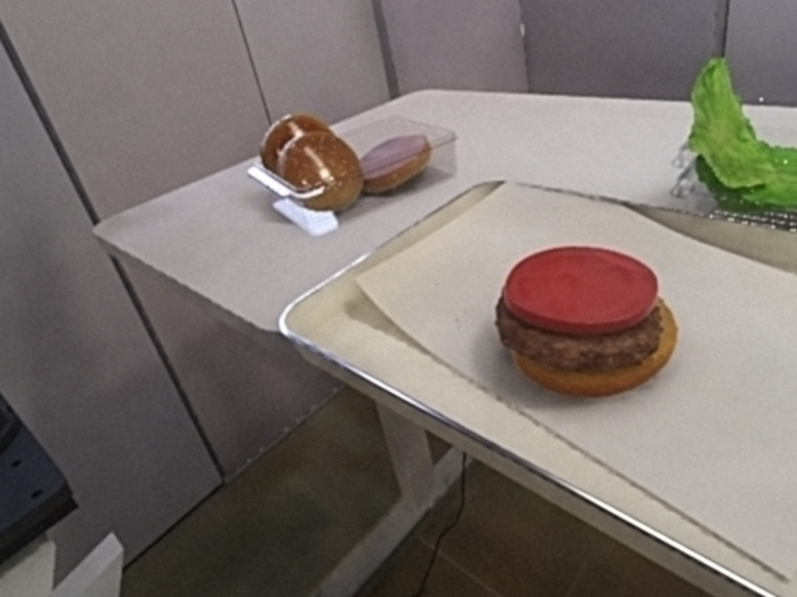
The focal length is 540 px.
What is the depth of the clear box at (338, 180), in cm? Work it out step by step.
Real size ≈ 20.9 cm
Endpoints: (271, 203), (455, 142)
Size in the image = √((455 - 271)² + (203 - 142)²) = 194 px
Distance from the camera = focal length · real size / size in the image = 540 · 20.9 / 194 = 58.2 cm
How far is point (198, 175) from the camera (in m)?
1.102
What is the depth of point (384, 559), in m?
1.056
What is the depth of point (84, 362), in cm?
100.6
